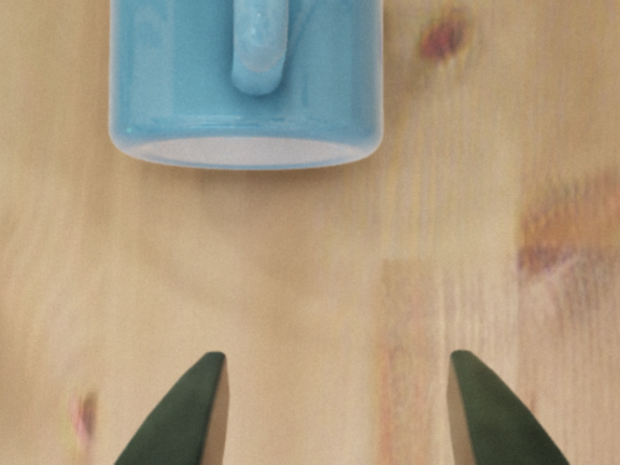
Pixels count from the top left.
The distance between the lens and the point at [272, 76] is 20 cm.
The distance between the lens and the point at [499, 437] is 13 cm.
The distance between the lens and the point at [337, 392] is 28 cm.
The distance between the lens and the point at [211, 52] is 20 cm.
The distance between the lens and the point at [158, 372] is 28 cm.
